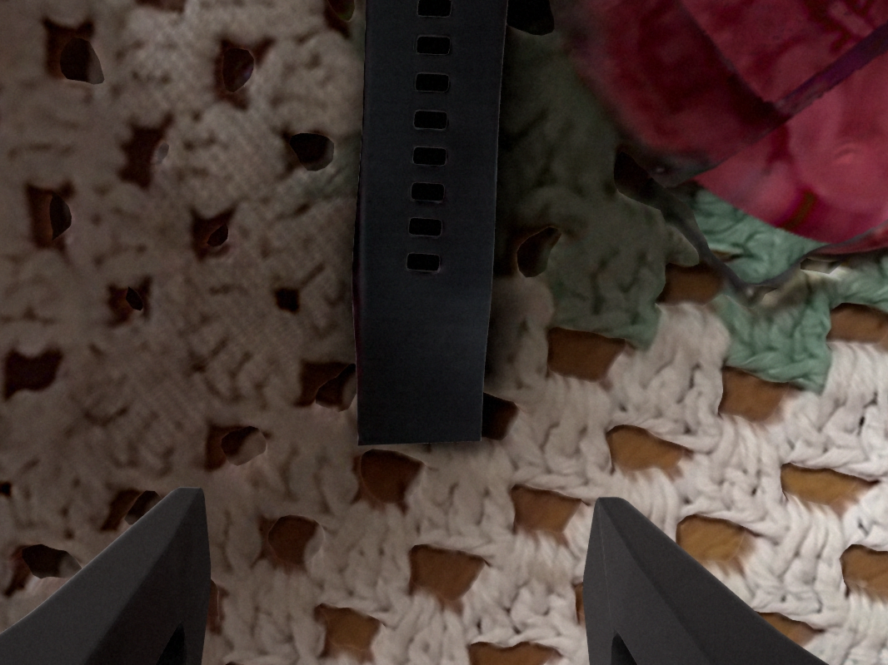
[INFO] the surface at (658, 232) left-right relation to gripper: Right.
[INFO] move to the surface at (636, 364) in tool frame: Right by 1.5 in / down by 0.5 in / forward by 2.2 in.
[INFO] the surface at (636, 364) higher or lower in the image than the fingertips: Higher.
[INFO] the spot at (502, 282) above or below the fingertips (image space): Above.
